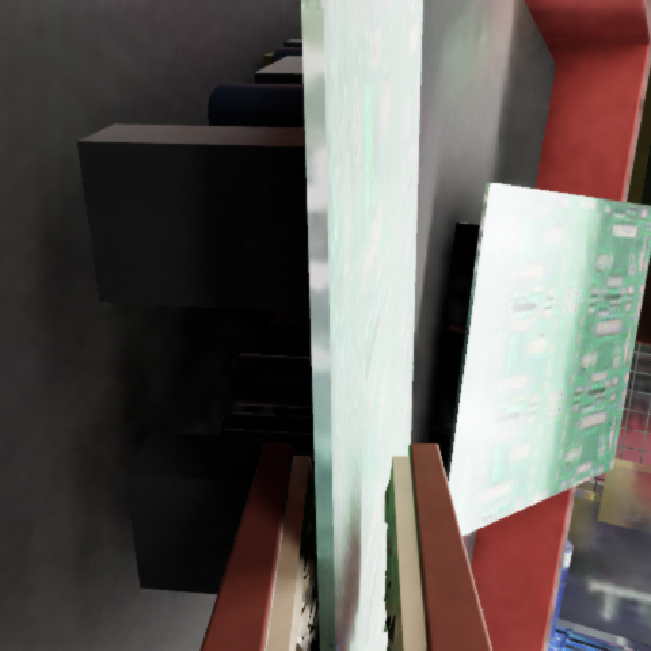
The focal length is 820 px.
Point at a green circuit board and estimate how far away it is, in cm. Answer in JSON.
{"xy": [507, 459], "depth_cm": 32.3}
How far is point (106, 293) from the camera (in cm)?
9.1
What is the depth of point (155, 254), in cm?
8.8
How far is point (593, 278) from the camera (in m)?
0.349
